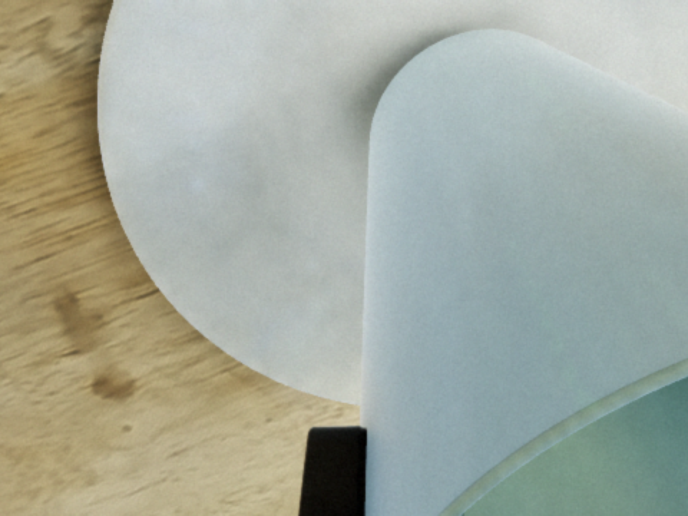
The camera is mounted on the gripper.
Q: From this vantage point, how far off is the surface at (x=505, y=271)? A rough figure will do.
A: 8 cm.
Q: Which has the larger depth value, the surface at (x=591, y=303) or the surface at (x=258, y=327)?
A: The surface at (x=258, y=327).
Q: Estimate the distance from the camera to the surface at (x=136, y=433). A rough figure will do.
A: 25 cm.
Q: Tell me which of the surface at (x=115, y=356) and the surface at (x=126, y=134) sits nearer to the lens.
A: The surface at (x=126, y=134).
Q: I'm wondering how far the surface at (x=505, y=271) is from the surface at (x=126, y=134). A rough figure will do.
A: 12 cm.
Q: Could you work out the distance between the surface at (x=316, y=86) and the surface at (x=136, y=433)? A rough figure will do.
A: 13 cm.
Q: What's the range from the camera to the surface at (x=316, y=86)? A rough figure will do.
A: 18 cm.
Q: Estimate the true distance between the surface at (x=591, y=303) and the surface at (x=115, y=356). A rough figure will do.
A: 19 cm.
